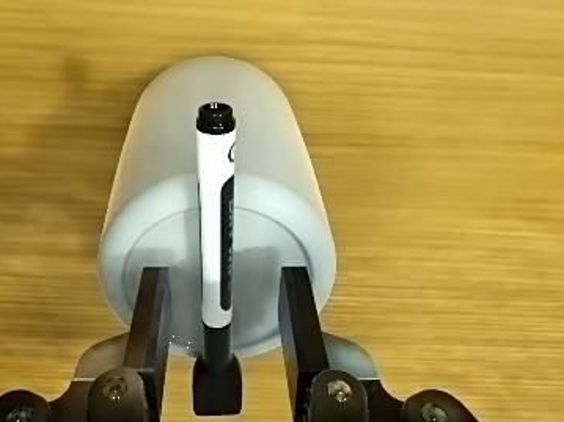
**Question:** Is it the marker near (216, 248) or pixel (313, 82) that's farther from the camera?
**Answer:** I think pixel (313, 82).

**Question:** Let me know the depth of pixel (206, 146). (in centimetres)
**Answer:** Roughly 12.0 centimetres from the viewpoint.

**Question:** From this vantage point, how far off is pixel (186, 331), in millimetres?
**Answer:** It's roughly 174 millimetres from the lens.

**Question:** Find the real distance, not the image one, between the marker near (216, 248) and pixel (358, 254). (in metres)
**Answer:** Looks like 0.195 metres.

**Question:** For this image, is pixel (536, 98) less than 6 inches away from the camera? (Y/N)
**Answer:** N

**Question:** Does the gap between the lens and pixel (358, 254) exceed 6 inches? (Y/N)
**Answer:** Y

